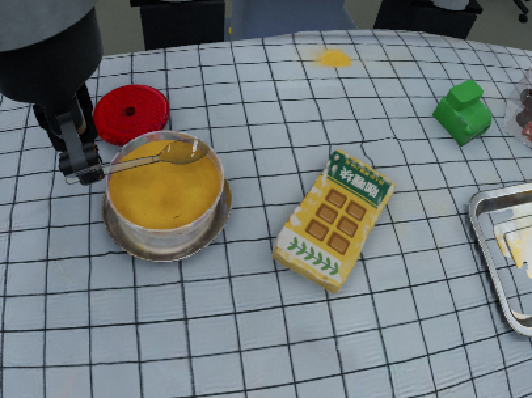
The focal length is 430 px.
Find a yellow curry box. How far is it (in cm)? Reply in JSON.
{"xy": [338, 202], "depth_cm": 44.8}
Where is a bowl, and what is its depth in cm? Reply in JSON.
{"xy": [195, 223], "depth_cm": 39.4}
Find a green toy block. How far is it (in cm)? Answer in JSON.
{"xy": [461, 110], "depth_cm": 50.1}
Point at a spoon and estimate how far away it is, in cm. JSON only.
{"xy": [184, 156], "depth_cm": 39.8}
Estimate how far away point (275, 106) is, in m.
0.537
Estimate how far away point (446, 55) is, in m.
0.607
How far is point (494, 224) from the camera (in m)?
0.464
